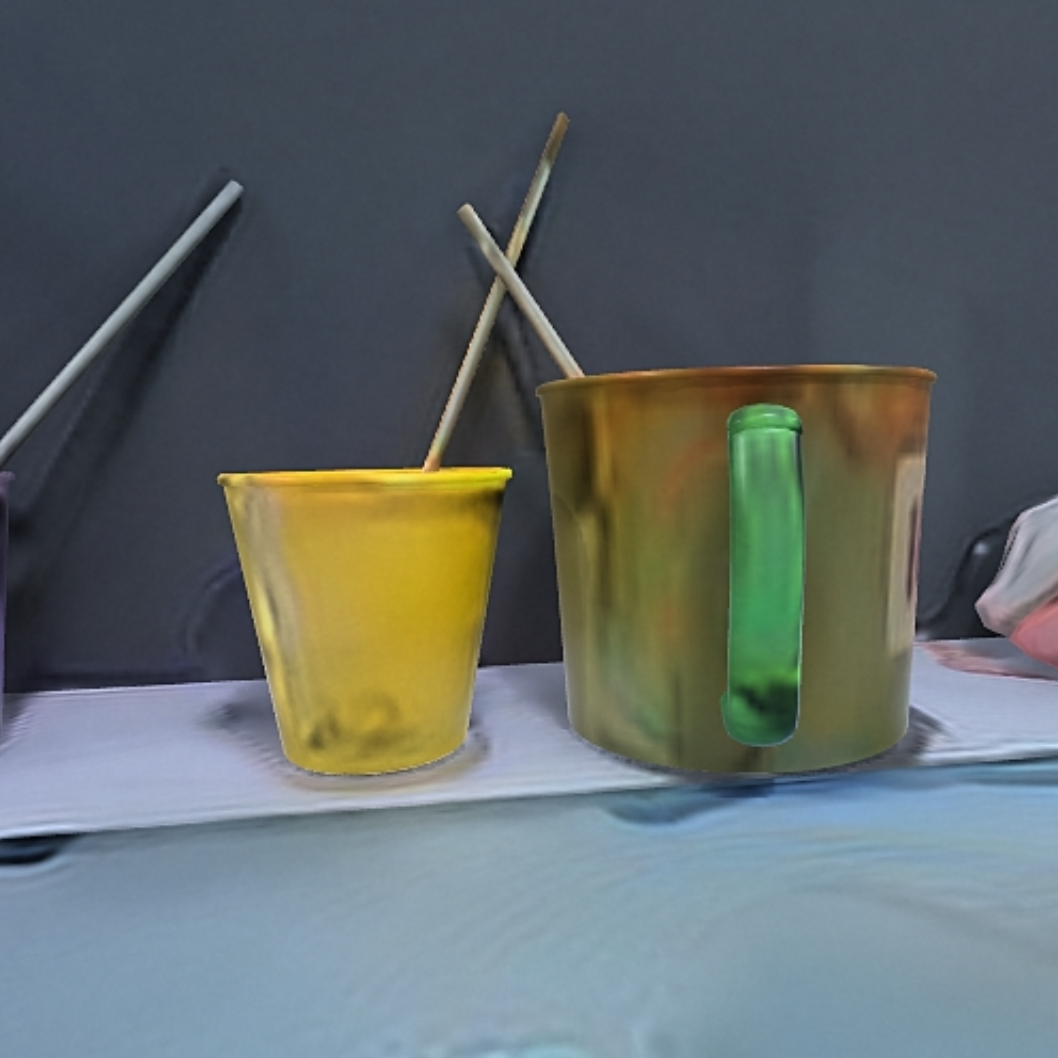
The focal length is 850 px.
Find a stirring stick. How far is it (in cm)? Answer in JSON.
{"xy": [444, 436], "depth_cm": 22.9}
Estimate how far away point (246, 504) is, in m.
0.177
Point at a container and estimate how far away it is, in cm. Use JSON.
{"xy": [692, 540], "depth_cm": 17.6}
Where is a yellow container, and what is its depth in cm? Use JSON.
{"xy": [389, 604], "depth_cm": 17.6}
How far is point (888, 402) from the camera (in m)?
0.179
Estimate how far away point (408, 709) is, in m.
0.183
